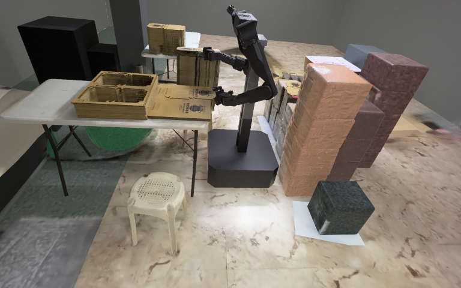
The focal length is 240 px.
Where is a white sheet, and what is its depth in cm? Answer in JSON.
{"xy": [307, 229], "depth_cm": 184.4}
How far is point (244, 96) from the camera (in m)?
1.556
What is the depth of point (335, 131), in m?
1.700
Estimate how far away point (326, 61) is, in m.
2.558
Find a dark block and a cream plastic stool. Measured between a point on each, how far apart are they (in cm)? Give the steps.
Dark block: pixel (341, 212), depth ≈ 164.8 cm
Cream plastic stool: pixel (156, 198), depth ≈ 139.9 cm
Gap in the image plane ≈ 121.3 cm
Depth gap = 164.8 − 139.9 = 24.9 cm
Total distance = √(gap in the image plane² + depth gap²) = √(121.3² + 24.9²) = 123.8 cm
